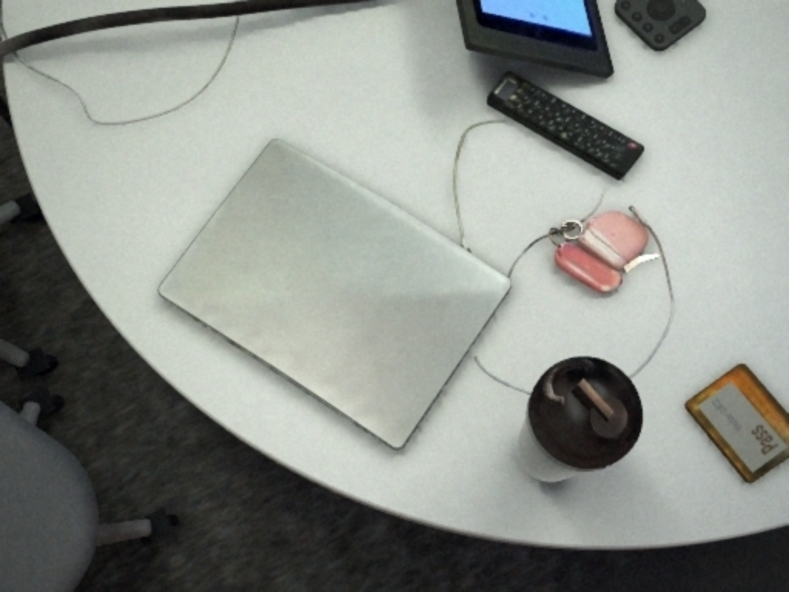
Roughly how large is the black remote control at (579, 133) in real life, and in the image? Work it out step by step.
Real span ~ 18.0 cm
Edges: (494, 85), (634, 164)
Span in pixels = sqrt((634 - 494)**2 + (164 - 85)**2) = 161 px
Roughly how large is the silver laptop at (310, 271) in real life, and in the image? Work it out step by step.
Real span ~ 31.4 cm
Edges: (215, 209), (457, 368)
Span in pixels = sqrt((457 - 215)**2 + (368 - 209)**2) = 290 px
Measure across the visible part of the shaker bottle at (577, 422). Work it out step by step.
Real span ~ 9.1 cm
Edges: (561, 361), (590, 471)
Span in pixels = sqrt((590 - 561)**2 + (471 - 361)**2) = 114 px
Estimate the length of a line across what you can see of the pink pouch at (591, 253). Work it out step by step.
Real span ~ 10.1 cm
Edges: (561, 269), (645, 227)
Span in pixels = sqrt((645 - 561)**2 + (269 - 227)**2) = 94 px
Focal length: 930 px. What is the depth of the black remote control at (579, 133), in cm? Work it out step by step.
Depth = focal length * real span / span in pixels = 930 * 18.0 / 161 = 104.0 cm
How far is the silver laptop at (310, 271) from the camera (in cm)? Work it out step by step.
Depth = focal length * real span / span in pixels = 930 * 31.4 / 290 = 100.7 cm
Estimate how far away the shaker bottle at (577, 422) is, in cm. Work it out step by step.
Depth = focal length * real span / span in pixels = 930 * 9.1 / 114 = 74.2 cm
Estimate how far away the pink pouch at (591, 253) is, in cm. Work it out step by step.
Depth = focal length * real span / span in pixels = 930 * 10.1 / 94 = 99.9 cm
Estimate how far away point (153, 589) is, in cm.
160.5
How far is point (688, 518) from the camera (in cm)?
92.9
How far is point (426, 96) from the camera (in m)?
1.08
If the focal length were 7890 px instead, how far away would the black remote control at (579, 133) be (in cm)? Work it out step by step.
Depth = focal length * real span / span in pixels = 7890 * 18.0 / 161 = 882.1 cm
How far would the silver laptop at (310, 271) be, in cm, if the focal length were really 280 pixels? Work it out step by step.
Depth = focal length * real span / span in pixels = 280 * 31.4 / 290 = 30.3 cm
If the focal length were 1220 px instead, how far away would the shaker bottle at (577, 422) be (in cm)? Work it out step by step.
Depth = focal length * real span / span in pixels = 1220 * 9.1 / 114 = 97.4 cm
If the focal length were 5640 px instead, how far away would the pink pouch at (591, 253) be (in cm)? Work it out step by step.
Depth = focal length * real span / span in pixels = 5640 * 10.1 / 94 = 606.0 cm
